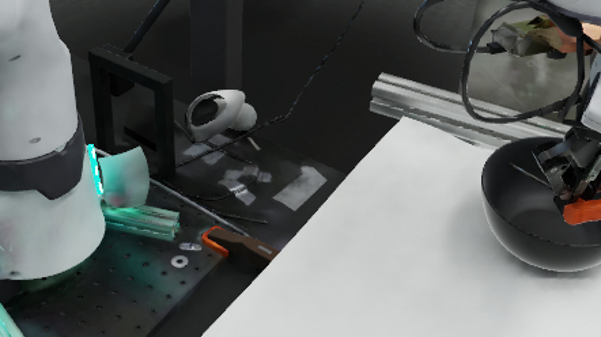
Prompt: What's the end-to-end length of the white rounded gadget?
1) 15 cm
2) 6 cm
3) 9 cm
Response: 3) 9 cm

